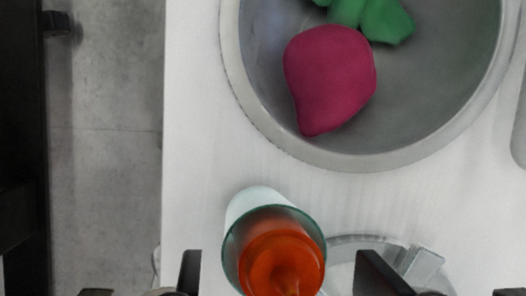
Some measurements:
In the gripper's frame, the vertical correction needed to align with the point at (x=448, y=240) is 2.1 cm down.
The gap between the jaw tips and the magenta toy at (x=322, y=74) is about 12.7 cm.
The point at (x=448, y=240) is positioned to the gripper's right.
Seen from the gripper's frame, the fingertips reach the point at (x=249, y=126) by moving 0.5 cm to the left, 4.8 cm up and 8.4 cm forward.
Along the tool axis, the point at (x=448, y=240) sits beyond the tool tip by 7.8 cm.
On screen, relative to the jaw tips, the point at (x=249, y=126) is higher.
